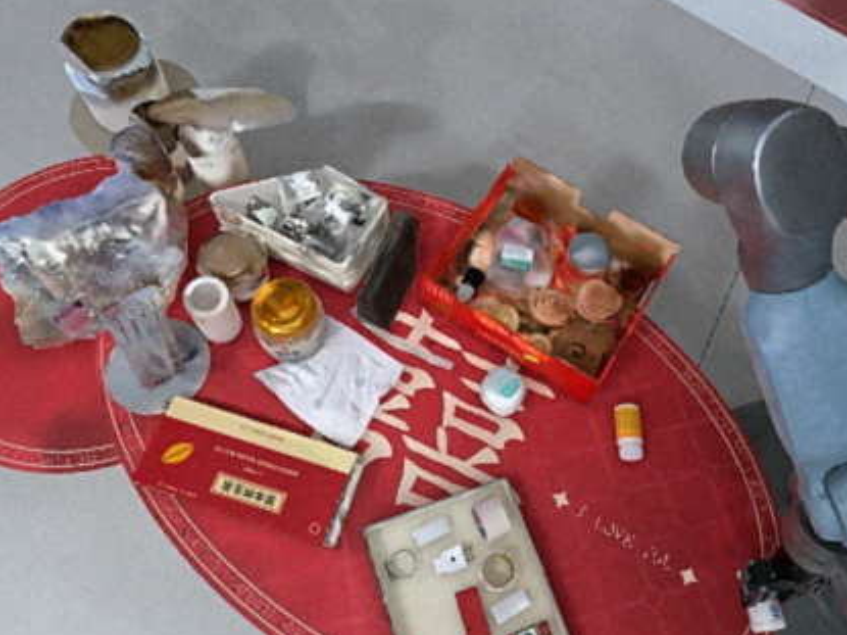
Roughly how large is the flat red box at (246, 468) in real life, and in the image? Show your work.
True size: about 29.2 cm
Endpoints: (153, 437), (350, 503)
Apparent size = sqrt((350 - 153)^2 + (503 - 437)^2) = 208 px
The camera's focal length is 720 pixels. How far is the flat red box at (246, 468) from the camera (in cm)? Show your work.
Distance from the camera = focal length * true size / apparent size = 720 * 29.2 / 208 = 101.1 cm
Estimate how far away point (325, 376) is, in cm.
108.4
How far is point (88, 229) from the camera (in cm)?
108.5
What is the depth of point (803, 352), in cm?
60.9
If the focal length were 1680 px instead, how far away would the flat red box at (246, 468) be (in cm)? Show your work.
Distance from the camera = focal length * true size / apparent size = 1680 * 29.2 / 208 = 235.8 cm
